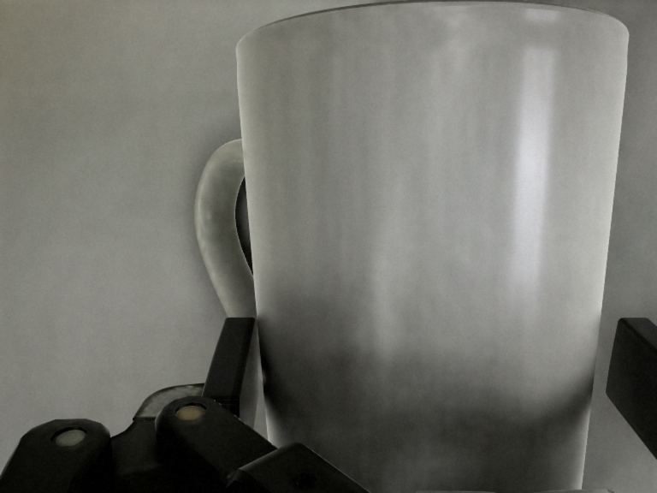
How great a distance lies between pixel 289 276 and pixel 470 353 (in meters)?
0.037

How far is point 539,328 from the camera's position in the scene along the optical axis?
0.120 metres

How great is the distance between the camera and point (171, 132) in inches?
8.41

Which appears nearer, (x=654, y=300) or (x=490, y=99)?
(x=490, y=99)

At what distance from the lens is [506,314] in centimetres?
11.7

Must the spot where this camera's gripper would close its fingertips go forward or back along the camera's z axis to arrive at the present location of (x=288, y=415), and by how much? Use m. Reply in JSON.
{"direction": "back", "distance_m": 0.035}

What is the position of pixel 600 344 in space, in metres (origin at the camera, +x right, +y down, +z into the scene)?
(0.075, 0.027, 0.182)

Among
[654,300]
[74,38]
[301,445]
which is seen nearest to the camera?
[301,445]

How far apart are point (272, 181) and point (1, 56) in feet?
0.508

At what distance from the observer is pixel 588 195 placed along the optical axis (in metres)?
0.122

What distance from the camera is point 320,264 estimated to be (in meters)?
0.122

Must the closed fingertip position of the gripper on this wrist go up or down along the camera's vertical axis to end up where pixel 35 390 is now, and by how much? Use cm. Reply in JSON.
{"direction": "down", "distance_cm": 2.9}

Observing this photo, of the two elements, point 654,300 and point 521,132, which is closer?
point 521,132

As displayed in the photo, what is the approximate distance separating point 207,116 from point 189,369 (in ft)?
0.269

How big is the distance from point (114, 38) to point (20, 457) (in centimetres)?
15.8

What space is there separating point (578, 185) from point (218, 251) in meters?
0.111

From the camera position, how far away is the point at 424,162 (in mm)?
111

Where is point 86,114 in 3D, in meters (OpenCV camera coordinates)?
(-0.082, -0.045, 0.222)

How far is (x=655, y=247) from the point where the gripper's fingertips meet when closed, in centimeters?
6.7

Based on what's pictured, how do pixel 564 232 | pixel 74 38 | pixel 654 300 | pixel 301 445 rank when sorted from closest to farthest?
1. pixel 301 445
2. pixel 564 232
3. pixel 654 300
4. pixel 74 38

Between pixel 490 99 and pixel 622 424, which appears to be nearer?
pixel 490 99

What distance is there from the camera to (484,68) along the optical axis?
0.357ft

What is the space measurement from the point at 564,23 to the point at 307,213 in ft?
0.181

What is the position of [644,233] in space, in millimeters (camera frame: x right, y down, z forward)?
(85, -4, 178)

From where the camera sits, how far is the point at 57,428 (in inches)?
4.17

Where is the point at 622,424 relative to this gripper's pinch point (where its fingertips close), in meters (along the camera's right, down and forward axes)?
(0.056, 0.027, 0.010)

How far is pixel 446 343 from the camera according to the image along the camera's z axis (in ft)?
0.382
